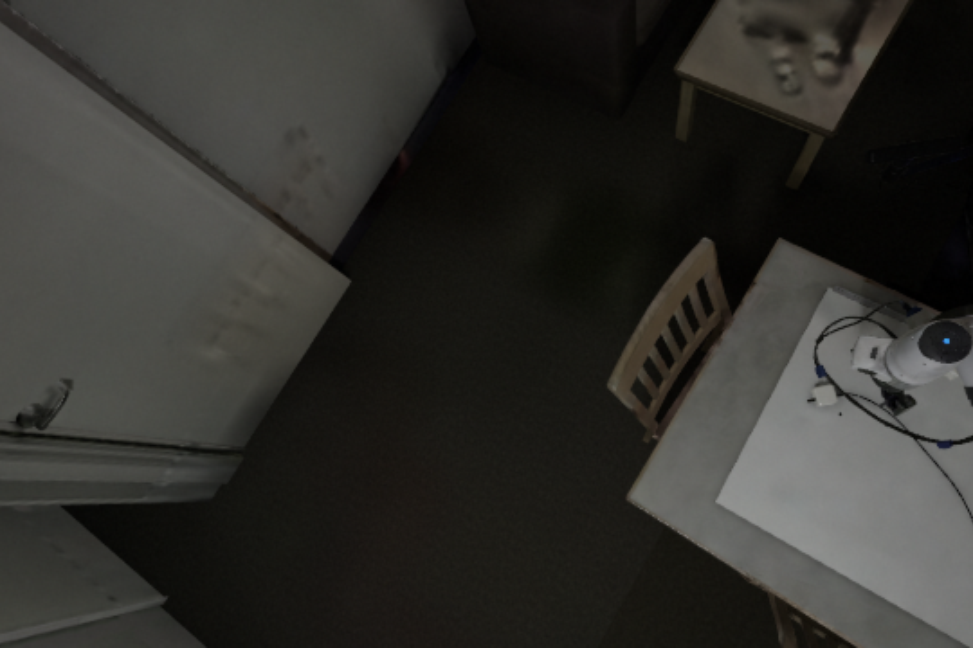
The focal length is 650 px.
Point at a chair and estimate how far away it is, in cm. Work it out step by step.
Location: (656, 321)
Endpoints: (630, 412), (717, 266)
Size in pixels = sqrt((717 - 630)^2 + (412 - 266)^2) = 170 px
Real size: about 42.6 cm
Distance = focal length * real size / size in pixels = 650 * 42.6 / 170 = 162.9 cm
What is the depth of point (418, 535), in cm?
239.7
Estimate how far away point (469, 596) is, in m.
2.309
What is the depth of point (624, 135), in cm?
262.5
